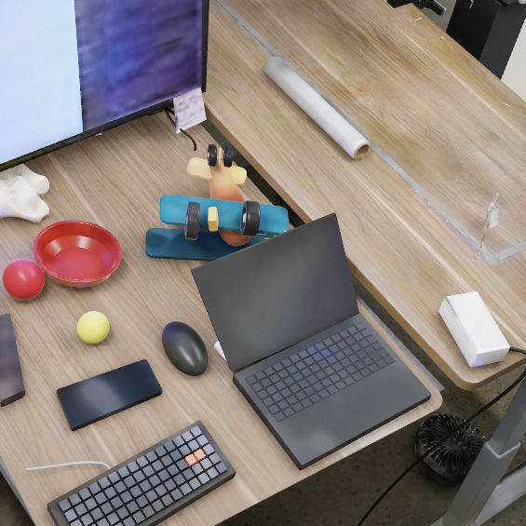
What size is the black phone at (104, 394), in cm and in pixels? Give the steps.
Physical size ≈ 17.0 cm
Endpoints: (63, 411), (154, 374)
Apparent size = √((154 - 63)² + (411 - 374)²) = 98 px
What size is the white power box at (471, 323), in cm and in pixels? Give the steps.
Physical size ≈ 14.7 cm
Endpoints: (455, 295), (493, 362)
Apparent size = √((493 - 455)² + (362 - 295)²) = 77 px
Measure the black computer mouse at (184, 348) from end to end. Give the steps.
Physical size ≈ 11.3 cm
Endpoints: (163, 327), (206, 370)
Apparent size = √((206 - 163)² + (370 - 327)²) = 61 px
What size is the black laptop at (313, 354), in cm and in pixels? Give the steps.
Physical size ≈ 38.4 cm
Endpoints: (255, 244), (358, 438)
Apparent size = √((358 - 255)² + (438 - 244)²) = 220 px
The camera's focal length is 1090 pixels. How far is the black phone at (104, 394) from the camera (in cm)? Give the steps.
Distance = focal length · physical size / apparent size = 1090 · 17.0 / 98 = 189.1 cm
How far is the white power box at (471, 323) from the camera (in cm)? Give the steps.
Distance = focal length · physical size / apparent size = 1090 · 14.7 / 77 = 208.1 cm
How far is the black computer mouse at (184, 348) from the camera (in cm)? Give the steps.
Distance = focal length · physical size / apparent size = 1090 · 11.3 / 61 = 201.9 cm
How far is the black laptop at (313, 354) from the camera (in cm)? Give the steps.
Distance = focal length · physical size / apparent size = 1090 · 38.4 / 220 = 190.3 cm
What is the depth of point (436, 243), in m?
2.205
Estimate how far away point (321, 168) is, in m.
2.292
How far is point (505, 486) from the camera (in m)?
2.872
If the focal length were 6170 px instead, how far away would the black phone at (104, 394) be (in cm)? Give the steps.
Distance = focal length · physical size / apparent size = 6170 · 17.0 / 98 = 1070.3 cm
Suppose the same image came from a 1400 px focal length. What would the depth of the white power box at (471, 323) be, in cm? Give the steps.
Distance = focal length · physical size / apparent size = 1400 · 14.7 / 77 = 267.3 cm
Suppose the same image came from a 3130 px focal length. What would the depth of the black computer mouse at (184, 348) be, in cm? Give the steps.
Distance = focal length · physical size / apparent size = 3130 · 11.3 / 61 = 579.8 cm
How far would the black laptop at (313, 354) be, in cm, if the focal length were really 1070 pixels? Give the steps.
Distance = focal length · physical size / apparent size = 1070 · 38.4 / 220 = 186.8 cm
